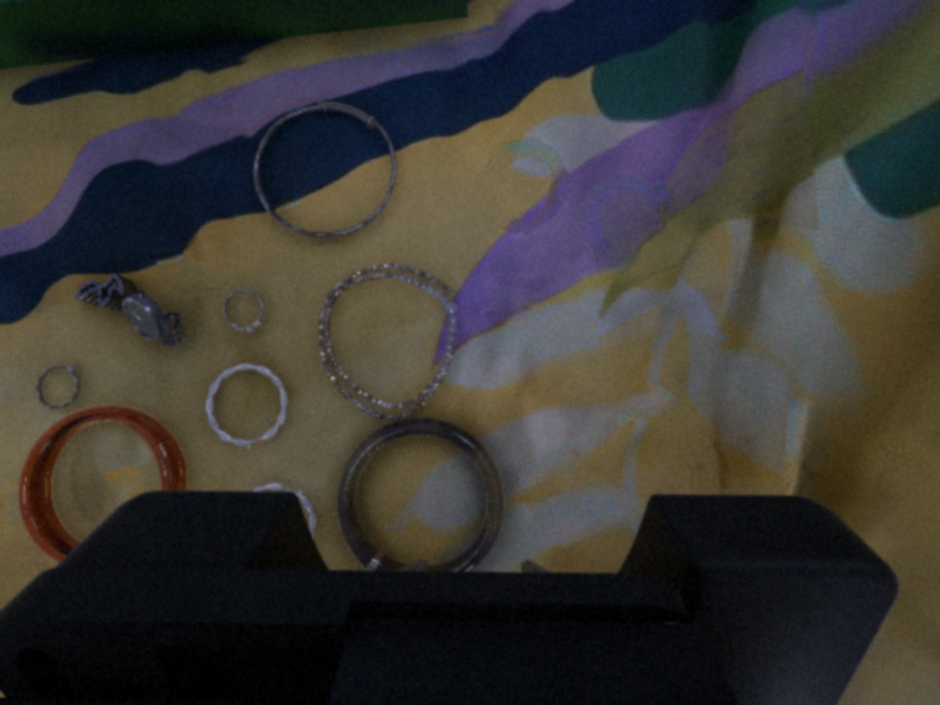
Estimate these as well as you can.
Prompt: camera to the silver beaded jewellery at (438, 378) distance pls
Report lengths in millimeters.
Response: Roughly 205 mm.

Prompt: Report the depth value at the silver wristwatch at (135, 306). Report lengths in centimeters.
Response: Close to 19.2 cm.

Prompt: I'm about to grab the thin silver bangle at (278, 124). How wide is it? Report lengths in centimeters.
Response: Maybe 7.0 cm.

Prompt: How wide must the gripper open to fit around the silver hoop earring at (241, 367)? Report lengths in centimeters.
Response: The silver hoop earring at (241, 367): about 3.9 cm.

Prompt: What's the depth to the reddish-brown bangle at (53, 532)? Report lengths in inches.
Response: The camera is 7.9 in from the reddish-brown bangle at (53, 532).

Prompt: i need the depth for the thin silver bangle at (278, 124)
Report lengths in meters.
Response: It's about 0.214 m away.

